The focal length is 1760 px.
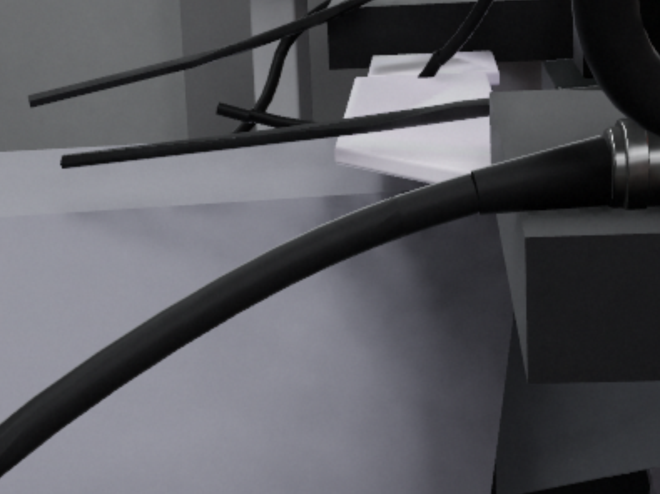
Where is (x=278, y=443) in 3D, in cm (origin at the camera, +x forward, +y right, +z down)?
(50.5, -1.5, 5.7)

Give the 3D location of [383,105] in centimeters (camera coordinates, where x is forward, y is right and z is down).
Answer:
(50.8, 1.5, -4.1)

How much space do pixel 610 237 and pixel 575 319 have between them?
1.3 cm

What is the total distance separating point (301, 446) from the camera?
1.654 feet

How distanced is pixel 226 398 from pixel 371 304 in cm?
5.0

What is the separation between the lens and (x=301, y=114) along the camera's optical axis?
4.900 feet

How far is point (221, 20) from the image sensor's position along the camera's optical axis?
2217 millimetres

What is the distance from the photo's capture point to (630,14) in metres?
0.234

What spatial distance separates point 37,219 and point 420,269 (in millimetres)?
114

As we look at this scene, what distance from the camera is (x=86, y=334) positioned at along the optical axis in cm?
51.1

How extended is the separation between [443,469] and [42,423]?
0.262 m

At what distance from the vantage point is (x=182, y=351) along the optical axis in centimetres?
50.9

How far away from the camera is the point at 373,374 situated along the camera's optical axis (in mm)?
506

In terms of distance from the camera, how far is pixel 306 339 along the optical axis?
1.666ft

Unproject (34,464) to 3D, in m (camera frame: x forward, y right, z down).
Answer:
(0.507, -0.086, 0.063)

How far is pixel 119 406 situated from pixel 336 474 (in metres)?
0.066

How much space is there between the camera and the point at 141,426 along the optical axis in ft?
1.663

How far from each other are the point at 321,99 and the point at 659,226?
1.985 meters
